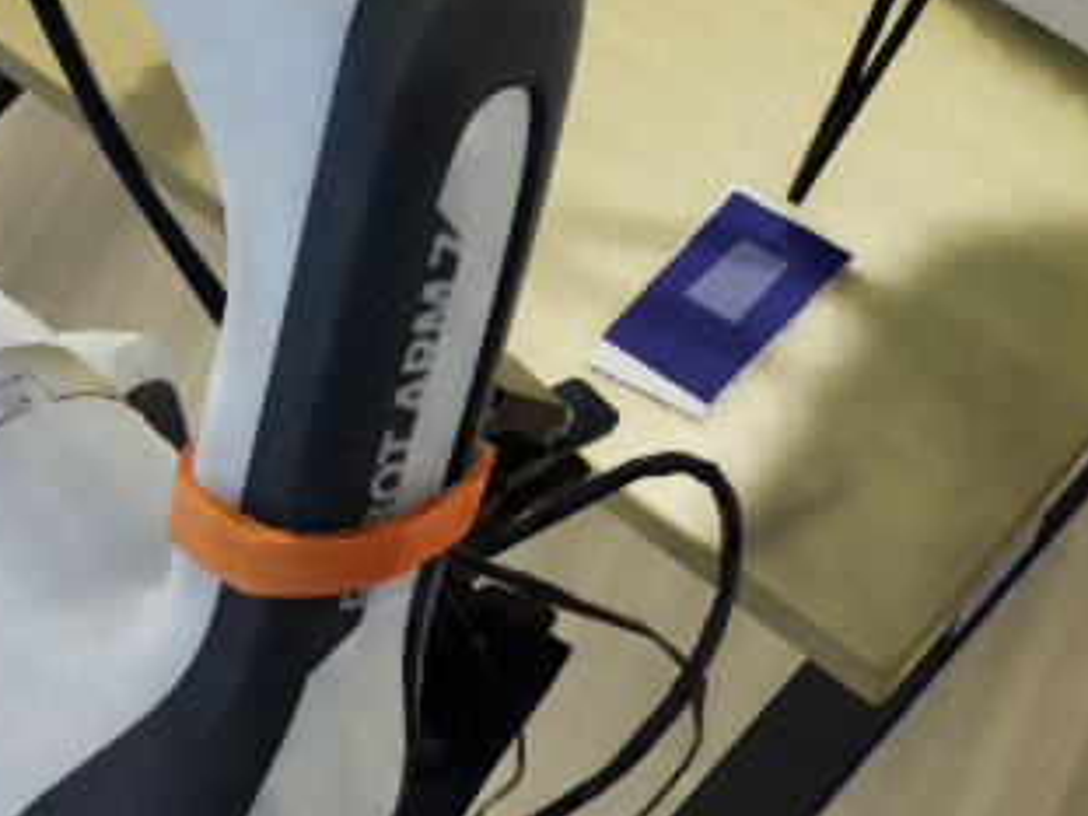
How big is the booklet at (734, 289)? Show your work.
Physical span ≈ 8.8 cm
Edges: (644, 395), (796, 217)
Span in pixels = √((796 - 644)² + (395 - 217)²) = 234 px
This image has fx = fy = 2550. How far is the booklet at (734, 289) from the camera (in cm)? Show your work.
Depth = focal length × physical span / span in pixels = 2550 × 8.8 / 234 = 95.9 cm
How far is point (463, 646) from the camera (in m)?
0.637
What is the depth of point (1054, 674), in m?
1.726
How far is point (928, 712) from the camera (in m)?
1.727
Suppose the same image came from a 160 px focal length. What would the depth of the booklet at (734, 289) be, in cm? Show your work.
Depth = focal length × physical span / span in pixels = 160 × 8.8 / 234 = 6.0 cm
